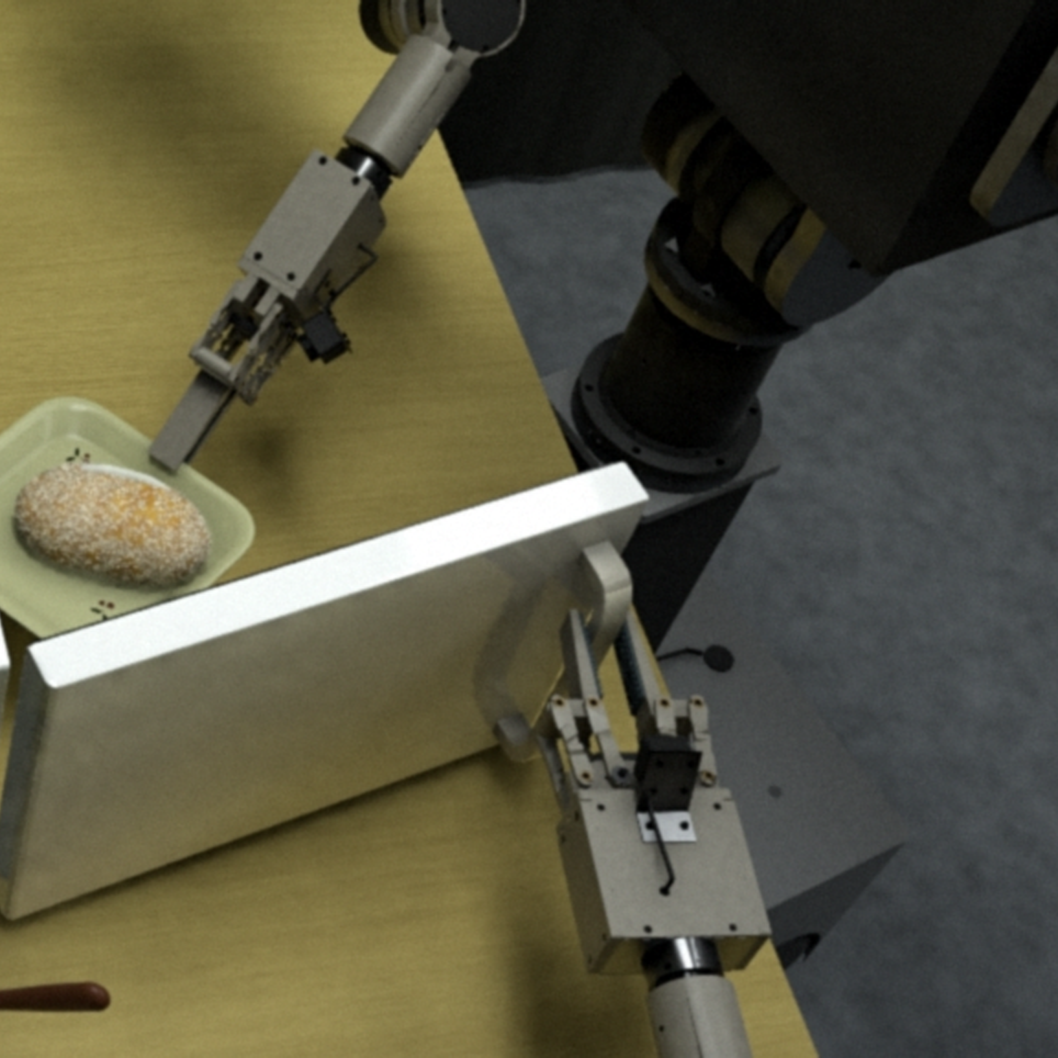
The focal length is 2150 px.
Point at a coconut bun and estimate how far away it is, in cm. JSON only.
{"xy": [144, 542], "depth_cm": 119.0}
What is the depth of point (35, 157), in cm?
154.8
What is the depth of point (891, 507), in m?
2.509
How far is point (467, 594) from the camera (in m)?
1.102
